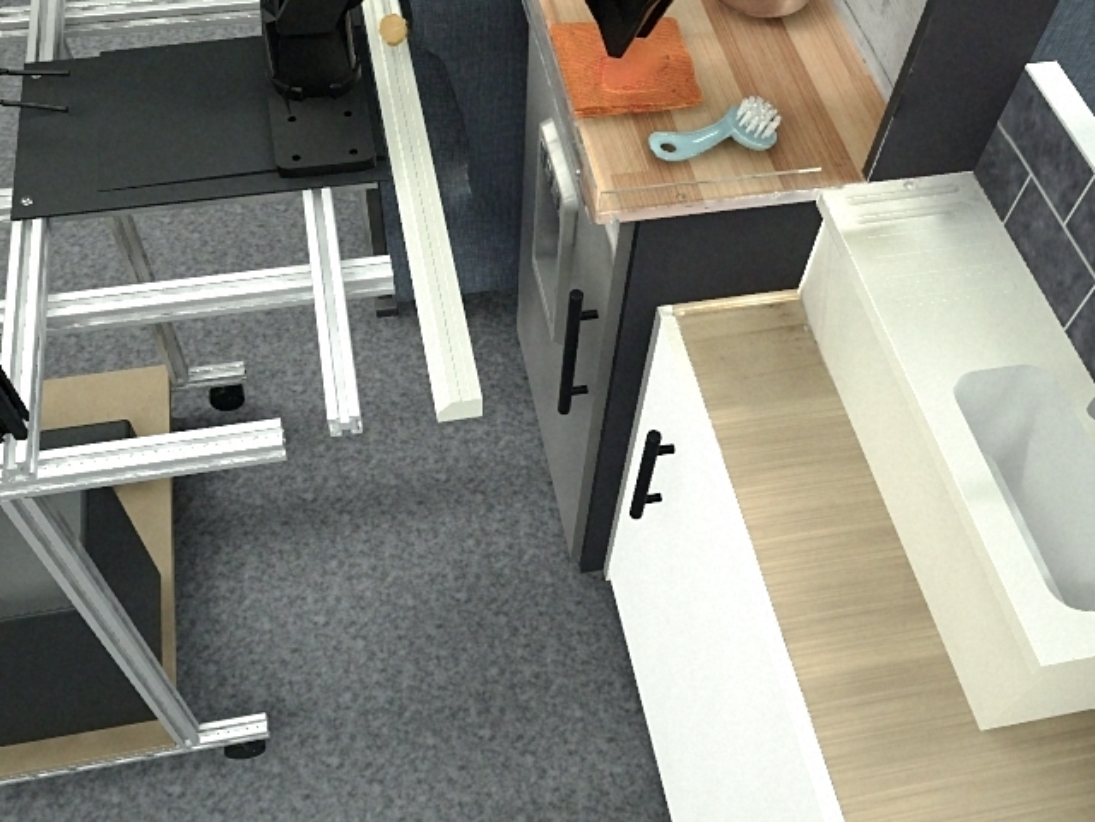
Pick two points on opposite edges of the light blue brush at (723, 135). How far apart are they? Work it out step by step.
Real size ≈ 9.6 cm
Edges: (660, 159), (776, 115)
Apparent size = √((776 − 660)² + (159 − 115)²) = 124 px
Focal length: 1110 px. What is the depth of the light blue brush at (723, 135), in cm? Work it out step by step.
Distance from the camera = focal length × real size ÷ apparent size = 1110 × 9.6 ÷ 124 = 85.9 cm
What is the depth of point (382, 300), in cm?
147.6
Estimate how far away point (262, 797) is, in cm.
113.0
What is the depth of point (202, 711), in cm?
117.6
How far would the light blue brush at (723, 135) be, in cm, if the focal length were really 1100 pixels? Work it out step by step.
Distance from the camera = focal length × real size ÷ apparent size = 1100 × 9.6 ÷ 124 = 85.2 cm
